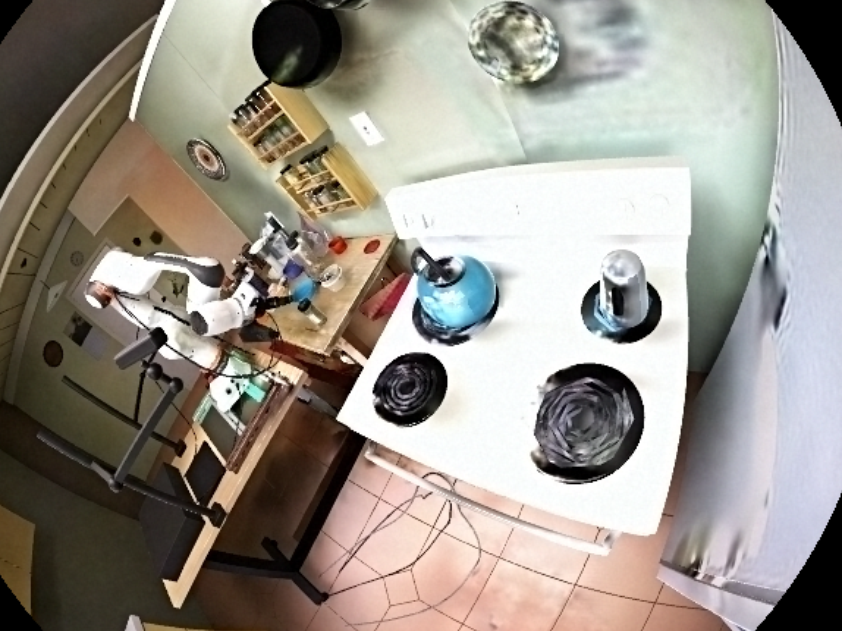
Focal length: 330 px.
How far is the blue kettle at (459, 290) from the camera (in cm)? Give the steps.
Actual size ≈ 19.6 cm
Opposite edges: (416, 283), (495, 297)
Apparent size = √((495 − 416)² + (297 − 283)²) = 80 px
Depth = focal length × actual size ÷ apparent size = 330 × 19.6 ÷ 80 = 80.9 cm
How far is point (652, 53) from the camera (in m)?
0.372
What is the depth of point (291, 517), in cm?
171.8
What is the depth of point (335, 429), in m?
2.002
